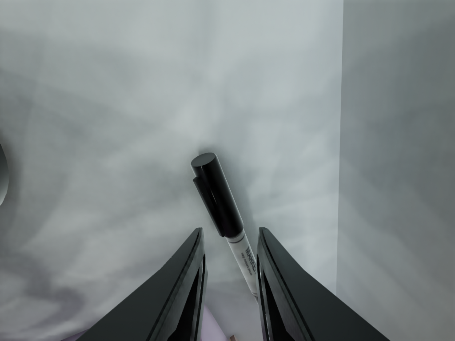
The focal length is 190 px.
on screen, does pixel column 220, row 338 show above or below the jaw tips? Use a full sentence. Pixel column 220, row 338 appears below the jaw tips in the image.
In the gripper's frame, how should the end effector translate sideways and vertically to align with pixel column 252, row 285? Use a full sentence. The sideways and vertical offset from the gripper's axis to pixel column 252, row 285 is 1.5 centimetres right and 5.0 centimetres down.
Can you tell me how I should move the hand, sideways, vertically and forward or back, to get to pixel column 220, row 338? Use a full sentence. I can touch pixel column 220, row 338 with my fingertips by moving 0.6 centimetres left, 11.1 centimetres down and 0.6 centimetres forward.
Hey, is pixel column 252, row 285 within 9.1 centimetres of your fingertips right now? yes
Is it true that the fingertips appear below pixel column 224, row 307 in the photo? No.
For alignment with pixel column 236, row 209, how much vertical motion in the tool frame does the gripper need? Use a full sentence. In tool coordinates, the vertical delta from the gripper's pointing axis to pixel column 236, row 209 is 1.3 centimetres up.
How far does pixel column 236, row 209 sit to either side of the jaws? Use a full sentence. The arm's lateral step to align the jaws with pixel column 236, row 209 is 0.3 centimetres right.
